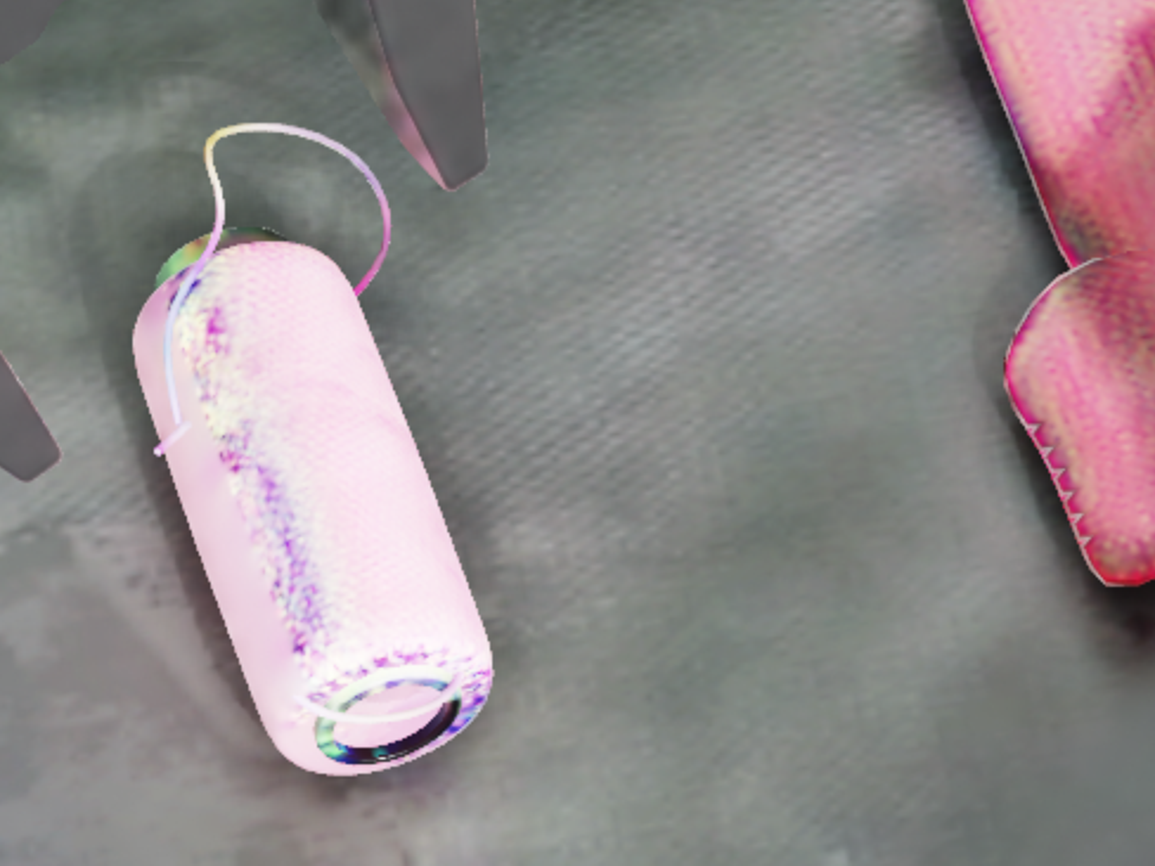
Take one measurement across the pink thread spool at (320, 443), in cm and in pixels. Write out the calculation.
Actual size ≈ 2.0 cm
Endpoints: (173, 478), (406, 424)
Size in the image = √((406 - 173)² + (478 - 424)²) = 239 px
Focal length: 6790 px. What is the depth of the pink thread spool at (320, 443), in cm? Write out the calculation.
Distance from the camera = focal length × actual size / size in the image = 6790 × 2.0 / 239 = 56.8 cm
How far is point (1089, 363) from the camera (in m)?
0.590
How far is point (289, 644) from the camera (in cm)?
56.0
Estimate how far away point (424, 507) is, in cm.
56.9
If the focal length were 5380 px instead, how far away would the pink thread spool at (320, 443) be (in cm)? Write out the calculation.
Distance from the camera = focal length × actual size / size in the image = 5380 × 2.0 / 239 = 45.0 cm
